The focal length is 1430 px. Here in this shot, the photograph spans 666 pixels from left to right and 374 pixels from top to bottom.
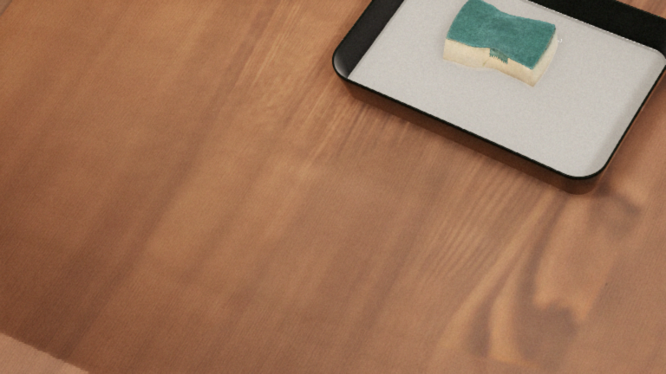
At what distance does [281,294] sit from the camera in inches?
47.45

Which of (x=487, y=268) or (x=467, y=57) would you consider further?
(x=467, y=57)

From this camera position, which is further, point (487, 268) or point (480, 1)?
point (480, 1)

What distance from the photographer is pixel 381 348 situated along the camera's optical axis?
3.830 feet

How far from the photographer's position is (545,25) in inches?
50.48

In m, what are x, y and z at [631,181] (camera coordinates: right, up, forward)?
(0.255, 0.005, 1.221)

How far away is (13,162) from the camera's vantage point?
1313mm

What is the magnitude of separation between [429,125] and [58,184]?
340 mm

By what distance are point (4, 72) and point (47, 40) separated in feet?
0.170

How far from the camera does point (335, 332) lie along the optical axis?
118.0 cm

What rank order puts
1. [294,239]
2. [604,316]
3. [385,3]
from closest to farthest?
[604,316] → [294,239] → [385,3]

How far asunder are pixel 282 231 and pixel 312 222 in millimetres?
27

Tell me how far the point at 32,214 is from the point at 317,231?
0.261m

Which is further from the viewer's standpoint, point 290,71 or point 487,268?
point 290,71

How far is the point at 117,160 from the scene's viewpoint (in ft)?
4.264

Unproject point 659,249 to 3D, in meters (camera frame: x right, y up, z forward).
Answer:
(0.271, -0.052, 1.184)

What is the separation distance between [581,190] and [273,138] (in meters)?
0.281

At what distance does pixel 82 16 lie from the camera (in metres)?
1.396

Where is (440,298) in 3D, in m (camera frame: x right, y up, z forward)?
(0.089, -0.092, 1.185)

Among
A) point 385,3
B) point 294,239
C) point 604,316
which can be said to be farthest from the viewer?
point 385,3

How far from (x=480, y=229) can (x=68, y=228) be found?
364 mm

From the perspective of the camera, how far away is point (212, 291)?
1215 mm

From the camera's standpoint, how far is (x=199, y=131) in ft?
4.284
